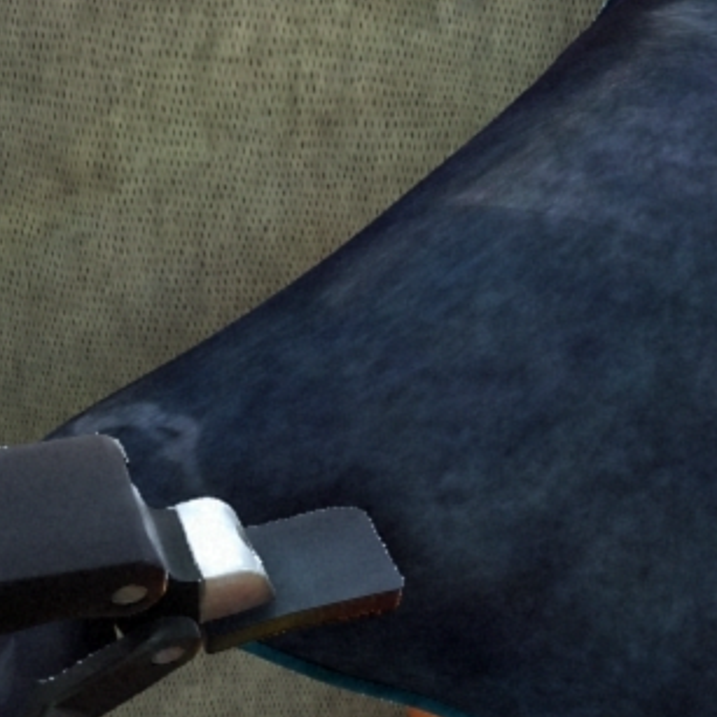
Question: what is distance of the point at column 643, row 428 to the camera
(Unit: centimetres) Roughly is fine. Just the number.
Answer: 18

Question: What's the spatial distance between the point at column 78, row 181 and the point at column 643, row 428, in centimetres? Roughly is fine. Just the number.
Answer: 32

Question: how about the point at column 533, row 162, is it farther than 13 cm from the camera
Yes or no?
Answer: yes

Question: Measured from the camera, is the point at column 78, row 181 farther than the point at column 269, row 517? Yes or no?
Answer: yes

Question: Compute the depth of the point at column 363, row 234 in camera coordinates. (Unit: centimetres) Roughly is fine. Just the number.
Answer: 24

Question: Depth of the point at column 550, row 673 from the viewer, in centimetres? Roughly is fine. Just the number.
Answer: 19

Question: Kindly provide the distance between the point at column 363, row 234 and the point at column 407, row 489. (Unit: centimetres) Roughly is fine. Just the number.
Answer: 7

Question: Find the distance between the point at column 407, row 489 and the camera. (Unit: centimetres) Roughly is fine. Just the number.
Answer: 20

